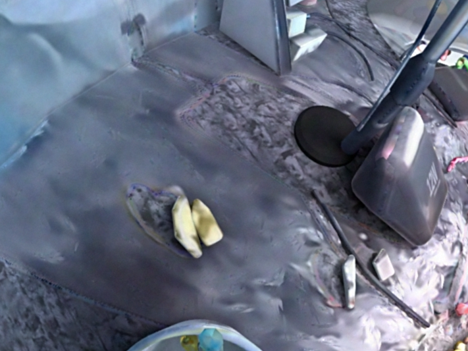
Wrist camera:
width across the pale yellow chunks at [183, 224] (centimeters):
4.0
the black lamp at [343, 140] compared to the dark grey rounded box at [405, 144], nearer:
dark grey rounded box
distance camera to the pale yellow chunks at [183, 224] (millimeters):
203
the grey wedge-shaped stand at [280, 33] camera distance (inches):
9.8
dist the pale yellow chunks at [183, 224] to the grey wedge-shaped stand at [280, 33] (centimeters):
19.2
